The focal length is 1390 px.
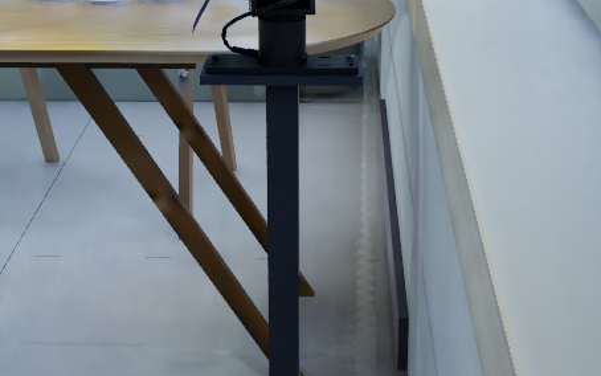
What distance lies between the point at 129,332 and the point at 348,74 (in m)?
0.860

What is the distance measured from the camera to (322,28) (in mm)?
2090

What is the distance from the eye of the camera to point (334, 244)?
285.0 centimetres

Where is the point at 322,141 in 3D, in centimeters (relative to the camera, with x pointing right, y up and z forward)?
(5.5, 11.8, 349.9)

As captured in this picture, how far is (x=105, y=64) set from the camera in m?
2.102

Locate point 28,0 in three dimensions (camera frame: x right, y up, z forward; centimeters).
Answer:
(-44.6, 30.7, 227.8)

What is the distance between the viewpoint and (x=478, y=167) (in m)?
1.211

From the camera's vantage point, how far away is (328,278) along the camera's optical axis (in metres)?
2.684

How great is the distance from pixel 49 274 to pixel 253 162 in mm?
778

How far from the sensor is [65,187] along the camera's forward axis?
3.173 metres

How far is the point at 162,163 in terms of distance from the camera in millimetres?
3333

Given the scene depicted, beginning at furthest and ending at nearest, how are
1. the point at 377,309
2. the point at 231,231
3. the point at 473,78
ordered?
the point at 231,231 > the point at 377,309 > the point at 473,78

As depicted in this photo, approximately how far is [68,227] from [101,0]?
2.670 ft

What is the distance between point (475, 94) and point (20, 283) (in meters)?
1.451

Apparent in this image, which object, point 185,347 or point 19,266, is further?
point 19,266

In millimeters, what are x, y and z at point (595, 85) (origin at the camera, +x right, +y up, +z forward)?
(308, 107, 1460)

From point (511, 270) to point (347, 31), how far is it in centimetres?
112.0

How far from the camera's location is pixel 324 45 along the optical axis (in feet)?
6.653

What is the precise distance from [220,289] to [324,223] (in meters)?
0.780

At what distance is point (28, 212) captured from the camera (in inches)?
118.93

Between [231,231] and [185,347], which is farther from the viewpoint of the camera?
[231,231]

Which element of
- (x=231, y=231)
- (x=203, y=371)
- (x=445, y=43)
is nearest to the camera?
(x=445, y=43)

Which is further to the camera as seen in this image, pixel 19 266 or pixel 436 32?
pixel 19 266
